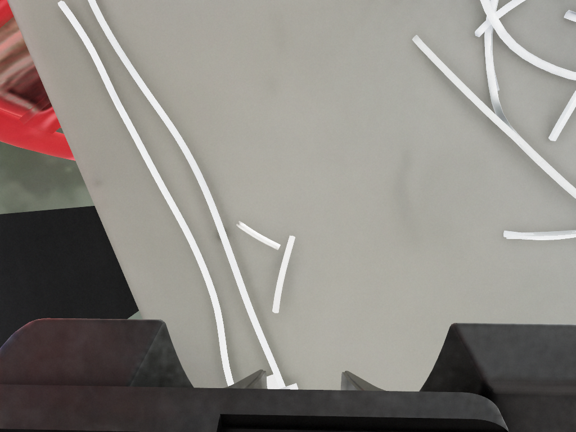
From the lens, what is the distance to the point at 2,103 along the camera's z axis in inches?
23.48

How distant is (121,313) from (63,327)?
1.513 ft

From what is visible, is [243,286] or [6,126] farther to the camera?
[6,126]

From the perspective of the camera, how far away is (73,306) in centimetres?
38.7

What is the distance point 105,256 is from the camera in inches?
18.06

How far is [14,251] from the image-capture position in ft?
1.071

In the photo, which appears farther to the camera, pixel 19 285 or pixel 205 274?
pixel 19 285

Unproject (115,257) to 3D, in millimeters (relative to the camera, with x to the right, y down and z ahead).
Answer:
(-208, 50, 479)

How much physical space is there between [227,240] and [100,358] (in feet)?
0.663

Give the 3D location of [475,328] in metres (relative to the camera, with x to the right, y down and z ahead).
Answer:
(0.024, 0.014, 0.050)

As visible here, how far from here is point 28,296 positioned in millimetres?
332

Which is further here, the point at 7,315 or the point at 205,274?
the point at 7,315

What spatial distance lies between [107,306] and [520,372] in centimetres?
46.6

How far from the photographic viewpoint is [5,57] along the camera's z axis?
52.5 cm

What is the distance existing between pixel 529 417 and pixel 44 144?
0.810 m

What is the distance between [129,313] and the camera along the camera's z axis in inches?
19.17

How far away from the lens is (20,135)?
2.085ft
